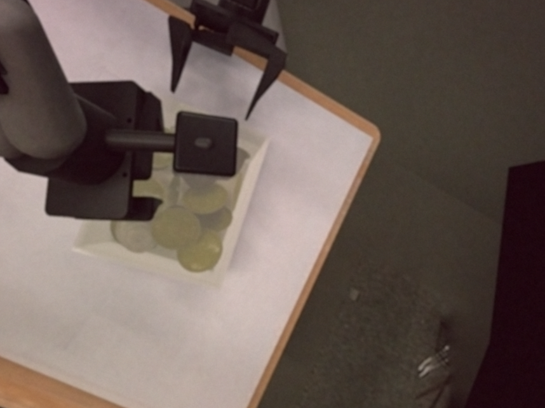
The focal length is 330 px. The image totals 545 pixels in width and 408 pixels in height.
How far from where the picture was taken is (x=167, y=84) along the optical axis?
0.476 meters

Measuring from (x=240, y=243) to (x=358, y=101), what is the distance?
912mm

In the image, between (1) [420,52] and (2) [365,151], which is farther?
(1) [420,52]

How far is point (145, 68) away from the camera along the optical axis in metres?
0.472

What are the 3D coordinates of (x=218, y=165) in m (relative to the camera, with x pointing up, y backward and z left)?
(0.026, -0.220, 0.035)

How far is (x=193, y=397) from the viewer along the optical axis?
17.79 inches

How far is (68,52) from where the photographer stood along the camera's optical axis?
454 millimetres

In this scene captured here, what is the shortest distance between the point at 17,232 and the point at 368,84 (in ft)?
3.747

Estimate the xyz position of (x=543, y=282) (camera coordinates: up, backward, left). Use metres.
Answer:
(-0.257, -1.072, -0.890)

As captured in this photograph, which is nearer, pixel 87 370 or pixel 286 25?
pixel 87 370

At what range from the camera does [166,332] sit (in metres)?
0.451

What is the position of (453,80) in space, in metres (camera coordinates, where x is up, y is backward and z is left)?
(0.489, -1.283, -0.719)

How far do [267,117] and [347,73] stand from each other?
828 mm

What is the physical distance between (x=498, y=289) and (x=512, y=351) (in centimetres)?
21.1

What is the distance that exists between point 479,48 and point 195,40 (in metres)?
1.377

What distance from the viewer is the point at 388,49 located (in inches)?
48.72

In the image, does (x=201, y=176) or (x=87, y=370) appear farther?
(x=87, y=370)

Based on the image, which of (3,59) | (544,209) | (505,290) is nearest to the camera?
(3,59)

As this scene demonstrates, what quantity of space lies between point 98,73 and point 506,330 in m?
1.426

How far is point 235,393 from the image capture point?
1.517ft

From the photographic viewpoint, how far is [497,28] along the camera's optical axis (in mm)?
1346

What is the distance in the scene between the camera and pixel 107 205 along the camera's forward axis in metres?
0.237

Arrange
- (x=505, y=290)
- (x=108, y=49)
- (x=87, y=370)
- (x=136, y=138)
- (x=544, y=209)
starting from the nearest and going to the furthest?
(x=136, y=138)
(x=87, y=370)
(x=108, y=49)
(x=544, y=209)
(x=505, y=290)
